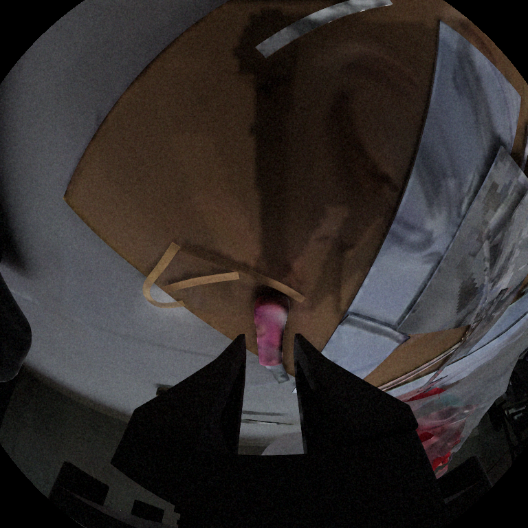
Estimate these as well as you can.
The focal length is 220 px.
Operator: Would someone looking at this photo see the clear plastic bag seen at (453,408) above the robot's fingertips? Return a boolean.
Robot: false
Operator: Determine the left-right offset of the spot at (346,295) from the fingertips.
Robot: right: 0.042m
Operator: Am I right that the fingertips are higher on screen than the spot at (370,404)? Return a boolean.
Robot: true
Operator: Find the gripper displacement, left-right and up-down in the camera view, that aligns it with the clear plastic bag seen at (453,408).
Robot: right: 0.338m; down: 0.245m
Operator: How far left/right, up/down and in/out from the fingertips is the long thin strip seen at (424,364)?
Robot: right: 0.181m; down: 0.094m; forward: 0.043m
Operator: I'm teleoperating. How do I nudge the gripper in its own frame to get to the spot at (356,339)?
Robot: right: 0.062m; down: 0.020m; forward: 0.021m
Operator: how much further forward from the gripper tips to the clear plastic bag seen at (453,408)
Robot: roughly 0.030m
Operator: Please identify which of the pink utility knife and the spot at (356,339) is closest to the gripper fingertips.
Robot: the pink utility knife
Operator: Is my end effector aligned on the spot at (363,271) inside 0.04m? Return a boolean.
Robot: false
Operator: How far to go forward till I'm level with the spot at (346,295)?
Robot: roughly 0.010m
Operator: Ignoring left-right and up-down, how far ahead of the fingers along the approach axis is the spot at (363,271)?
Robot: roughly 0.006m
